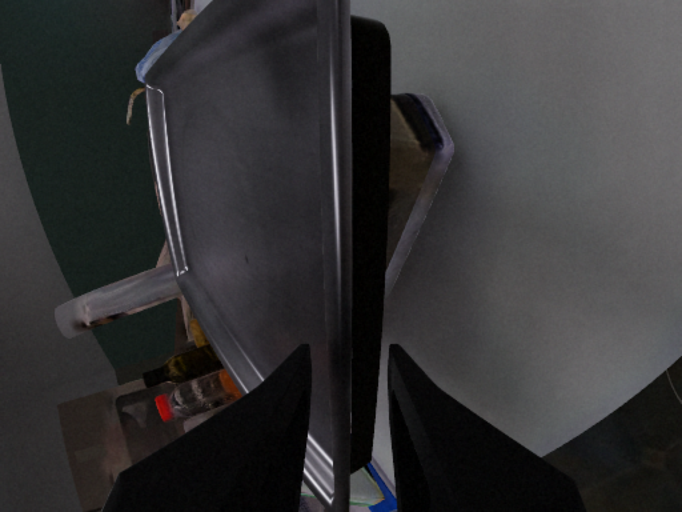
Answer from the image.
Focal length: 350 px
For alignment with the spot at pixel 378,178, what lateral step should the arm take, in m? Use signs: + is right.
0.008
The spot at pixel 378,178 — how far ahead of the fingertips along the approach axis, in m?
0.014
Compute the distance along the gripper's forward axis from the finger tips to the spot at pixel 173,52. Report lengths in m.
0.119
Quick one: fingertip distance to the spot at pixel 288,127, in m?
0.082
Is moving up or moving down in the wrist cam view what aims the gripper at the spot at pixel 378,178?
up
alignment move for the spot at pixel 173,52, in m? Positive means right and up.
[-0.107, 0.114]
